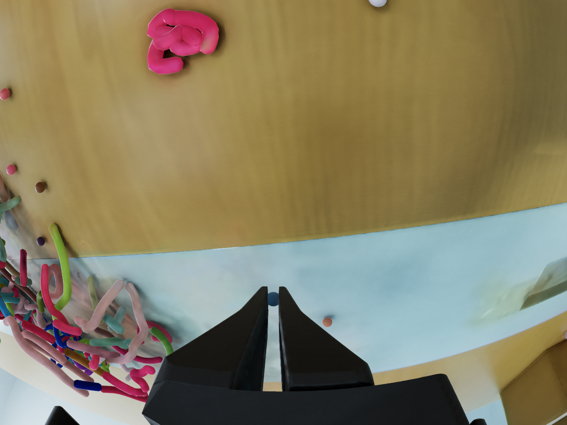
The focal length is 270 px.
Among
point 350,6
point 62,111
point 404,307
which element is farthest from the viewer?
point 404,307

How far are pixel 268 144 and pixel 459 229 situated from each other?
12.2cm

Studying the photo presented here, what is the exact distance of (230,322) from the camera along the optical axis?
0.268 ft

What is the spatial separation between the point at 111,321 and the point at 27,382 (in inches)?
48.77

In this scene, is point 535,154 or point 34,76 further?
point 535,154

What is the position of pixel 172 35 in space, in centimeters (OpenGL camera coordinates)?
(-4.3, 6.8, -8.4)

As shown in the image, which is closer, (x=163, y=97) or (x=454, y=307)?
(x=163, y=97)

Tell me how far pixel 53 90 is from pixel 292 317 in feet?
0.517

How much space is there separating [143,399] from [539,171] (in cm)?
32.9

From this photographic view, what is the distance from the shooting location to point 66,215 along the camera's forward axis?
0.140 metres

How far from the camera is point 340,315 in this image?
0.185 m

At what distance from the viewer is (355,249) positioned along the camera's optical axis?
15.0 cm

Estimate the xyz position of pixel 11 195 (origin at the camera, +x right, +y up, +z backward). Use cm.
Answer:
(-20.2, 1.3, -13.2)

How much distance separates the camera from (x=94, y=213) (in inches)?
5.48

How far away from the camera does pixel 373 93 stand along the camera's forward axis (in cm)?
10.3

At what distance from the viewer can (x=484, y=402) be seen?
452 mm

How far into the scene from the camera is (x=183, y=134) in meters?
0.115
